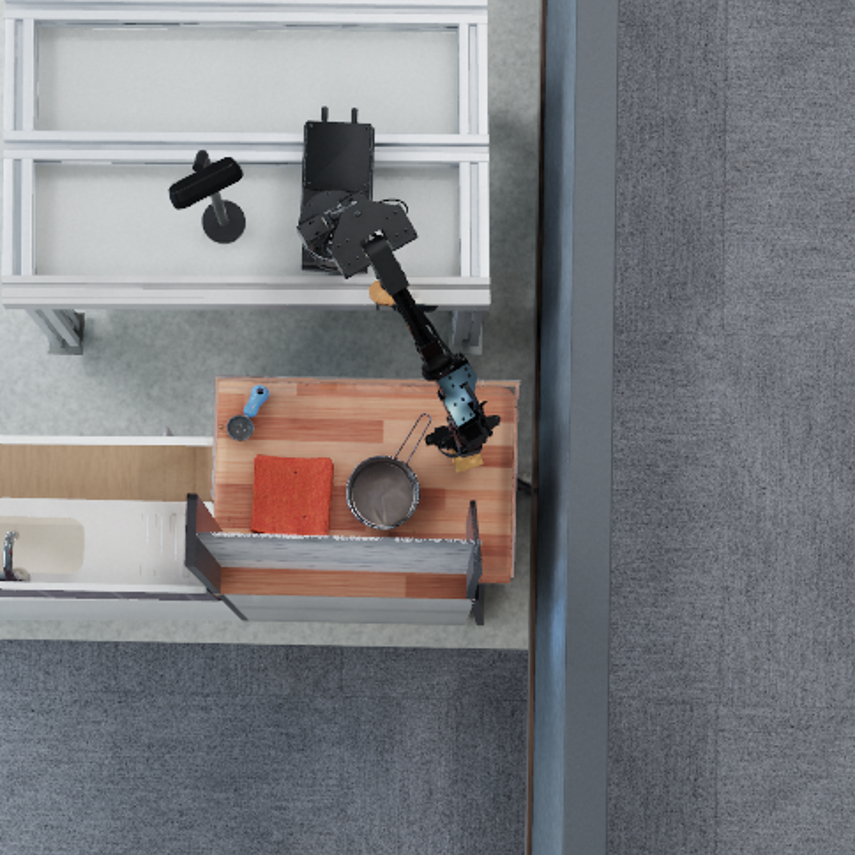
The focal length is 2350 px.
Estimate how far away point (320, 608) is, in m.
3.403
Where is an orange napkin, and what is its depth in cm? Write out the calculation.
Position in the image: (304, 490)
Edge pixels: (254, 492), (332, 498)
Size in pixels = √((332 − 254)² + (498 − 492)²) = 78 px
Physical size ≈ 10.4 cm
Depth = focal length × physical size ÷ size in pixels = 2350 × 10.4 ÷ 78 = 313.3 cm
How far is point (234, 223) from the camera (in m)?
3.230
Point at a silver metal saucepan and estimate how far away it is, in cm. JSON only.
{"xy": [393, 491], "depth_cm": 317.9}
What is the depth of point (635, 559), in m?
3.763
